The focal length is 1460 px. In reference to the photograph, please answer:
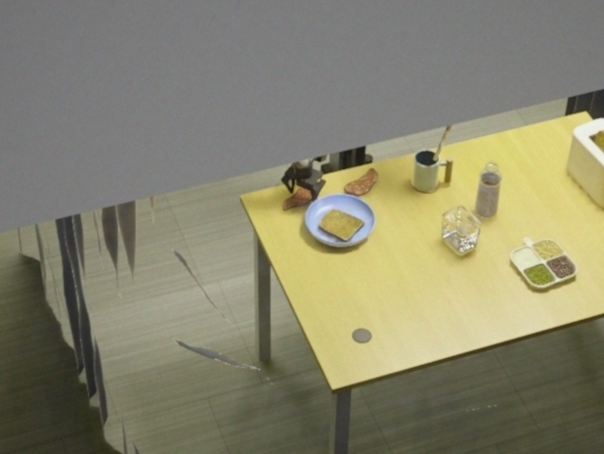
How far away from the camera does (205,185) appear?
18.263 ft

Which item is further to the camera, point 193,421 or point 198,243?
point 198,243

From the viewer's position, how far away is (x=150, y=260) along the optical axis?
528.7 centimetres

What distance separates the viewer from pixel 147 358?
16.297 feet

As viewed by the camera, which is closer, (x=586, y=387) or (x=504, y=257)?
(x=504, y=257)

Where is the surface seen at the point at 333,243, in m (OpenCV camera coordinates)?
(0.093, 0.047, 4.301)

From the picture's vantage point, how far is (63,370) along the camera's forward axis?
16.166ft

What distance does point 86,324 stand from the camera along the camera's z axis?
181.68 inches

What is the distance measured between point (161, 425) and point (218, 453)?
219 mm

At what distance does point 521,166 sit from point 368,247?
23.87 inches

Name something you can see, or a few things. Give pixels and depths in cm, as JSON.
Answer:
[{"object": "white divided tray", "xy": [555, 263], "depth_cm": 427.7}, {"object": "wire container", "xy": [460, 244], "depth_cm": 427.5}, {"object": "light blue plate", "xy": [347, 204], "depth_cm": 444.9}, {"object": "juice bottle", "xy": [486, 198], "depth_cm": 436.8}, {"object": "pale green cup", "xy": [419, 181], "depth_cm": 447.9}]

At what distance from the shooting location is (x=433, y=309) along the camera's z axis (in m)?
4.169

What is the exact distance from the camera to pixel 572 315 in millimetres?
4160

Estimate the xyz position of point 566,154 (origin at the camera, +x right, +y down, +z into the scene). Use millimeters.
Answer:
(840, -231, 4638)

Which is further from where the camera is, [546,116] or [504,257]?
[546,116]

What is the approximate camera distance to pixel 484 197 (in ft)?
14.332

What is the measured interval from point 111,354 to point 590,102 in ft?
6.882

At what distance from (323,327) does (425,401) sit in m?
0.866
